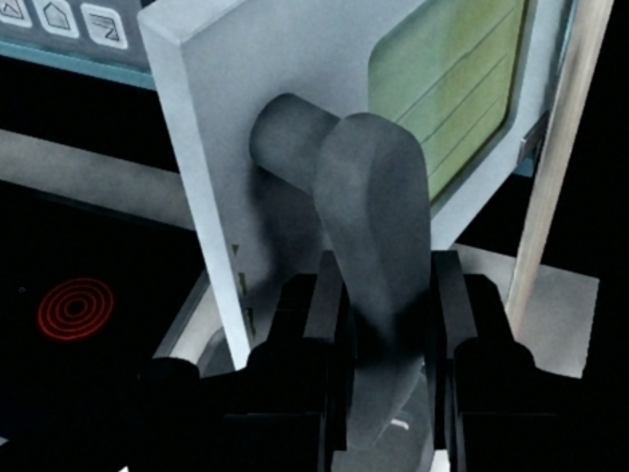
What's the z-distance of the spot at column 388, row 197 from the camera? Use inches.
Around 4.6 in.
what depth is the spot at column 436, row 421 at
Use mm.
129 mm, roughly.
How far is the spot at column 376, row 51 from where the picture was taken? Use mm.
151 mm or so.
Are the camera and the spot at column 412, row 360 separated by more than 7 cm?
Yes.
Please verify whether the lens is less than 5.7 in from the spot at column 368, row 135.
Yes.
